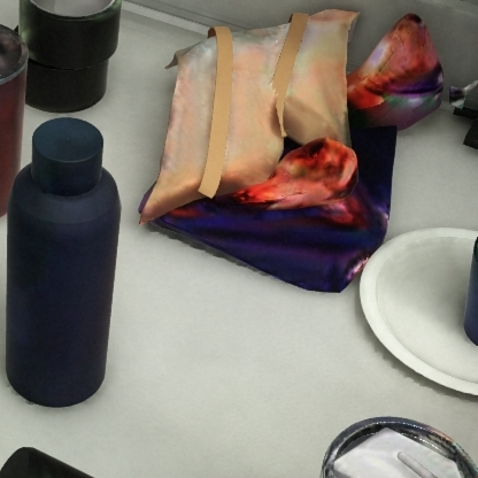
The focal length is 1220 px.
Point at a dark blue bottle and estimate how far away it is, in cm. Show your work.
Pixel: (77, 306)
Edge pixels: (7, 283), (113, 289)
Apparent size = √((113 - 7)² + (289 - 283)²) = 106 px
Physical size ≈ 7.1 cm
Depth = focal length × physical size / apparent size = 1220 × 7.1 / 106 = 81.7 cm
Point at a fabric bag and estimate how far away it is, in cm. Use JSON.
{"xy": [211, 146], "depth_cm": 101.8}
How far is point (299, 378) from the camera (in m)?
0.915
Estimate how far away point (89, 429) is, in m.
0.868
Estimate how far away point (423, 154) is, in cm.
111.1
